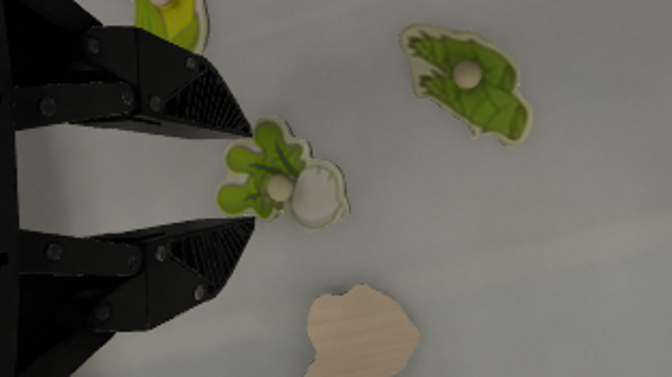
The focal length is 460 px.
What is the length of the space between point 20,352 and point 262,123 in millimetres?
151

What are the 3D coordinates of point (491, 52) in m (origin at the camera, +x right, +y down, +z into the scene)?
(0.076, -0.065, 0.209)

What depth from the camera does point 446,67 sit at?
21.5cm

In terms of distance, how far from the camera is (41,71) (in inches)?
4.46

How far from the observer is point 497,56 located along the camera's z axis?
0.21 metres

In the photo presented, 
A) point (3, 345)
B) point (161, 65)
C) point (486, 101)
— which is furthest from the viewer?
point (486, 101)

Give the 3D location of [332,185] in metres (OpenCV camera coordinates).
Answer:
(0.000, -0.002, 0.231)

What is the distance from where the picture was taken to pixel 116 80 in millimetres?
126

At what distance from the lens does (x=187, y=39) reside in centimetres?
24.7

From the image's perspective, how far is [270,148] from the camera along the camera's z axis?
0.782ft

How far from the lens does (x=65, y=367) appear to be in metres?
0.11

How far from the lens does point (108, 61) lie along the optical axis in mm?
119

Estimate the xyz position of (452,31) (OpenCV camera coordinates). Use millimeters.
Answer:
(58, -76, 214)

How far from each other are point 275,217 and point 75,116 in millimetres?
137

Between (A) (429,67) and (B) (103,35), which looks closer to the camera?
(B) (103,35)

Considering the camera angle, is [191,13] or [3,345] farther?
[191,13]

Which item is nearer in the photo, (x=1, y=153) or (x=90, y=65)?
(x=1, y=153)

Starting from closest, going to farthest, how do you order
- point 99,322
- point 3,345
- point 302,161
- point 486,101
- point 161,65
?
point 3,345
point 99,322
point 161,65
point 486,101
point 302,161

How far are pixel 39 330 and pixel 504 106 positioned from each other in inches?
7.43

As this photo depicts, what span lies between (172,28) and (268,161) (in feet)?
0.28

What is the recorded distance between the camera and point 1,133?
0.253 feet

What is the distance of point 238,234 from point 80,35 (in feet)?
0.30

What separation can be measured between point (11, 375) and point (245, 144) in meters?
0.17
